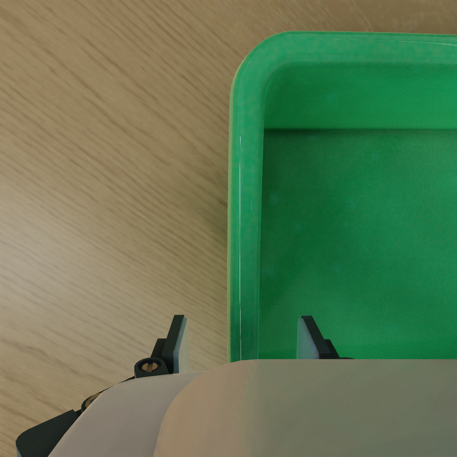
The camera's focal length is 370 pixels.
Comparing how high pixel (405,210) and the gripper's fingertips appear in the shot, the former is higher.
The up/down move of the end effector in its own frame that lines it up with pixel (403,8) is 0.203 m up.
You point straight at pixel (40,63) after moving 0.134 m left and 0.155 m up.
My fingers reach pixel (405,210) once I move 0.137 m right, 0.050 m up and 0.122 m forward.
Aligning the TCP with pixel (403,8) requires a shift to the right.
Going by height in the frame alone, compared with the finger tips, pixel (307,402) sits lower.
